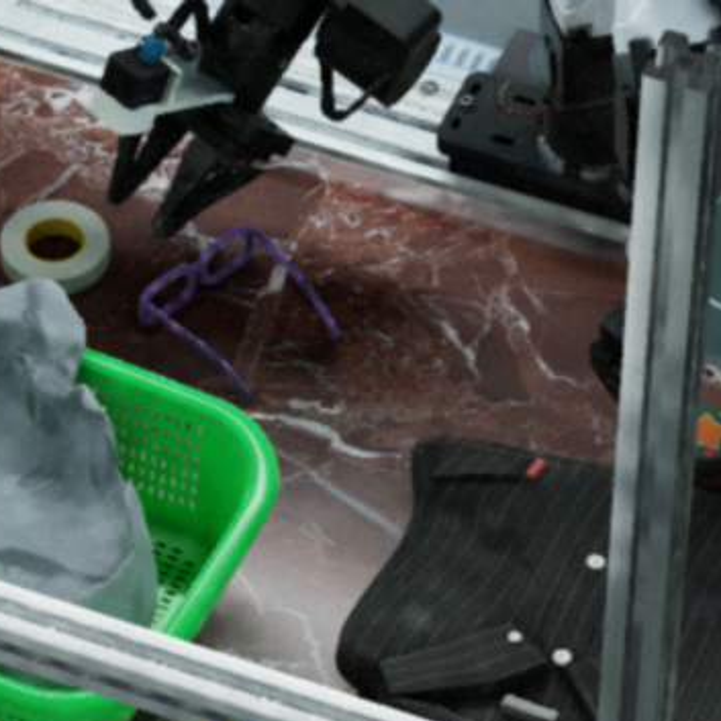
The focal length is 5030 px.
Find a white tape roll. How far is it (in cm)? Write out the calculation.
Position in the image: (33, 215)
Edges: (0, 247), (109, 247)
Apparent span = 109 - 0 = 109 px
Physical span ≈ 7.2 cm
Distance = focal length * physical span / apparent span = 5030 * 7.2 / 109 = 332.3 cm
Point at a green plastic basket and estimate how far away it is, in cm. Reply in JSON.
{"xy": [250, 478], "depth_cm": 306.7}
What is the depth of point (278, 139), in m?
3.217
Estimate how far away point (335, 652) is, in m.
3.052
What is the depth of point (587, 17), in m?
3.192
